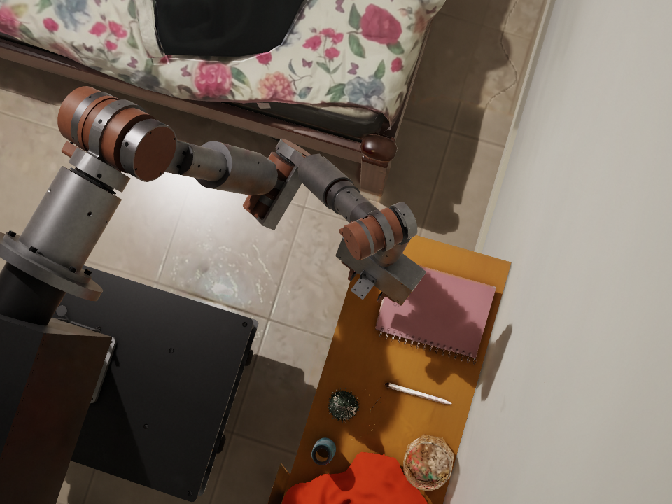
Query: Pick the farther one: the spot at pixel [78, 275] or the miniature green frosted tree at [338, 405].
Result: the miniature green frosted tree at [338, 405]
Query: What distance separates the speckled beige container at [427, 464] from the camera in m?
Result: 1.58 meters
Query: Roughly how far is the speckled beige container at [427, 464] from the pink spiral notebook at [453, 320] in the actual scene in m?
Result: 0.28 meters
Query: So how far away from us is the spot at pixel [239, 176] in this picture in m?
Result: 1.26 meters
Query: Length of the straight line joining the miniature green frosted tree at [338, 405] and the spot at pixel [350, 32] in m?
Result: 0.98 meters
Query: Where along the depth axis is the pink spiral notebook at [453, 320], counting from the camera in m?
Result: 1.60 meters
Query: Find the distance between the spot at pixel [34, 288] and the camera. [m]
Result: 1.08 meters
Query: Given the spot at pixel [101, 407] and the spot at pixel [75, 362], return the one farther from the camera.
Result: the spot at pixel [101, 407]
